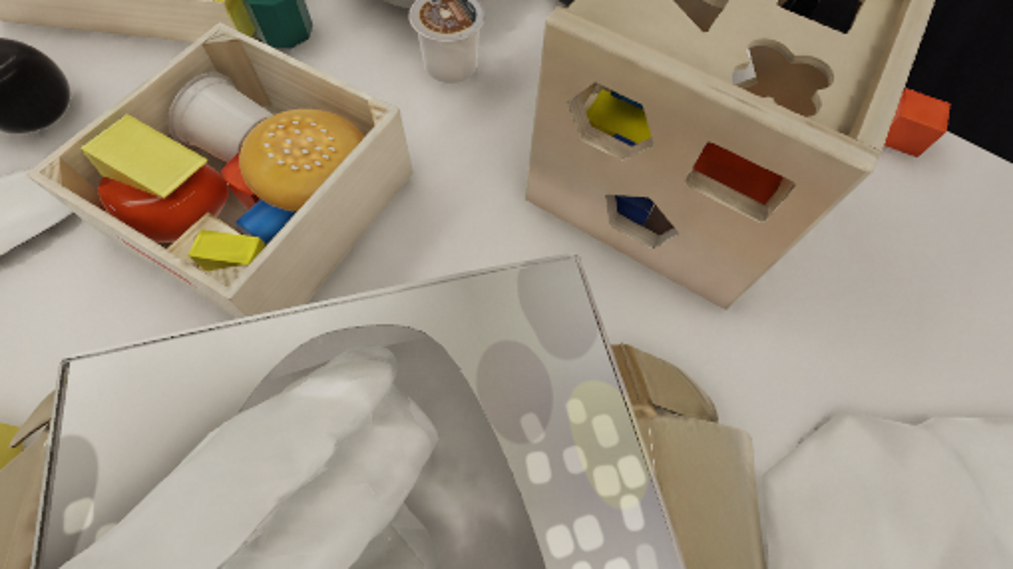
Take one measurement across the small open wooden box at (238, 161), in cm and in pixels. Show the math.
Actual size ≈ 14.6 cm
Edge pixels: (139, 85), (350, 248)
Apparent size = √((350 − 139)² + (248 − 85)²) = 267 px
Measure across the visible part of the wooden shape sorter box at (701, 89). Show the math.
Actual size ≈ 13.8 cm
Edge pixels: (543, 31), (879, 156)
Apparent size = √((879 − 543)² + (156 − 31)²) = 358 px
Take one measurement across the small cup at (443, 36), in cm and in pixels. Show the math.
Actual size ≈ 3.9 cm
Edge pixels: (417, 36), (477, 36)
Apparent size = 477 − 417 = 60 px
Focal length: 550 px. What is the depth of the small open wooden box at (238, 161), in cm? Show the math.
Distance from the camera = focal length × actual size / apparent size = 550 × 14.6 / 267 = 30.1 cm
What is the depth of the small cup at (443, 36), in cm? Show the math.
Distance from the camera = focal length × actual size / apparent size = 550 × 3.9 / 60 = 35.8 cm
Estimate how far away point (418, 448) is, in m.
0.105
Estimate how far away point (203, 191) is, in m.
0.294
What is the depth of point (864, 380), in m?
0.305
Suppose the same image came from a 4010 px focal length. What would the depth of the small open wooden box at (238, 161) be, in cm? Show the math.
Distance from the camera = focal length × actual size / apparent size = 4010 × 14.6 / 267 = 219.3 cm
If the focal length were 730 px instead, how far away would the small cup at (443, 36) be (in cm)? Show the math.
Distance from the camera = focal length × actual size / apparent size = 730 × 3.9 / 60 = 47.5 cm
